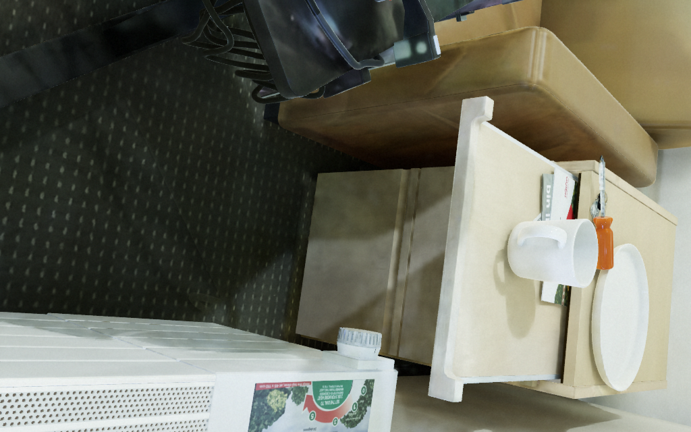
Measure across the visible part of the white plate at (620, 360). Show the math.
Physical size ~ 26.2 cm
Edges: (616, 390), (624, 244)
Apparent size = sqrt((624 - 616)**2 + (390 - 244)**2) = 146 px
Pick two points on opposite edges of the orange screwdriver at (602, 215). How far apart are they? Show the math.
Physical size ~ 18.7 cm
Edges: (599, 157), (605, 269)
Apparent size = sqrt((605 - 599)**2 + (269 - 157)**2) = 112 px
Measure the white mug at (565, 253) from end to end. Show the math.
Physical size ~ 12.8 cm
Edges: (507, 253), (597, 253)
Apparent size = 597 - 507 = 90 px
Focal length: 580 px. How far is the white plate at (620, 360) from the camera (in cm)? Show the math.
Distance from the camera = focal length * physical size / apparent size = 580 * 26.2 / 146 = 104.1 cm
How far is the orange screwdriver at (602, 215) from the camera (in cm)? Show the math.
Distance from the camera = focal length * physical size / apparent size = 580 * 18.7 / 112 = 96.8 cm
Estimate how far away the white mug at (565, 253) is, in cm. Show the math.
Distance from the camera = focal length * physical size / apparent size = 580 * 12.8 / 90 = 82.5 cm
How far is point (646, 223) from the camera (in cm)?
120.1
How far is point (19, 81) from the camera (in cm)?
92.7
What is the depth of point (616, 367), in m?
1.061
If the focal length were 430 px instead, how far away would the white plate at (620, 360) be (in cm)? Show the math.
Distance from the camera = focal length * physical size / apparent size = 430 * 26.2 / 146 = 77.2 cm
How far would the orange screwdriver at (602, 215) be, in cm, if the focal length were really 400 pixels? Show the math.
Distance from the camera = focal length * physical size / apparent size = 400 * 18.7 / 112 = 66.8 cm
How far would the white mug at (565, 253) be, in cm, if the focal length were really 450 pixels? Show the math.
Distance from the camera = focal length * physical size / apparent size = 450 * 12.8 / 90 = 64.0 cm
